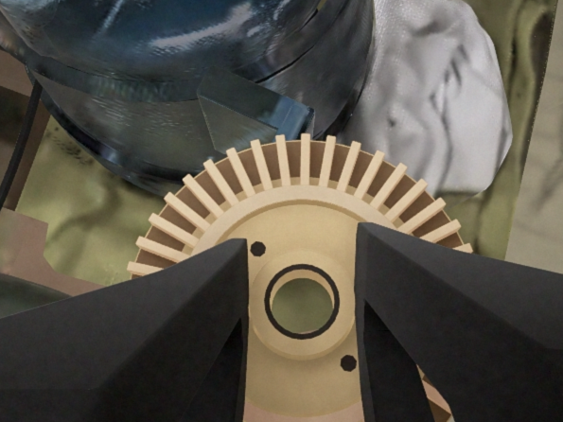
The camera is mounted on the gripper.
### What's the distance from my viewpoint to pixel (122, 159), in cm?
26.6

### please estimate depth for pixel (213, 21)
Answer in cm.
16.9

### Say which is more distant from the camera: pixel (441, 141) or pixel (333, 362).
pixel (441, 141)

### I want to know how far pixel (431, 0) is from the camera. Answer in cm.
29.5

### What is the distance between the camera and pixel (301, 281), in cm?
29.5

